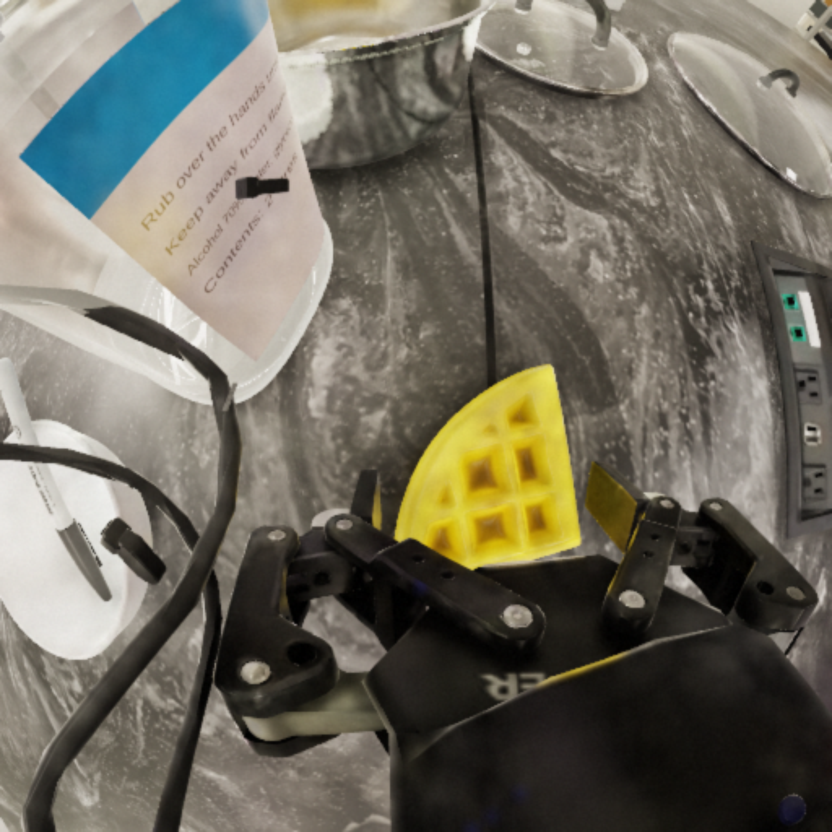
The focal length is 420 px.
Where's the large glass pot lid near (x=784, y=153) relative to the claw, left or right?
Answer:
right
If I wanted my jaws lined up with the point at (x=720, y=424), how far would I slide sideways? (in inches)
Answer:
right by 6.1 inches
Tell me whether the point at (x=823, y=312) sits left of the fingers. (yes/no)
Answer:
no
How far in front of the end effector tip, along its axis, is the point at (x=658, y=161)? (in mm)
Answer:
about 110 millimetres
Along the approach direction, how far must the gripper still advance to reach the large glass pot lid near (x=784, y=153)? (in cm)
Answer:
about 11.2 centimetres
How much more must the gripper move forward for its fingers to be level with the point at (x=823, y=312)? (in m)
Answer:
about 0.068 metres
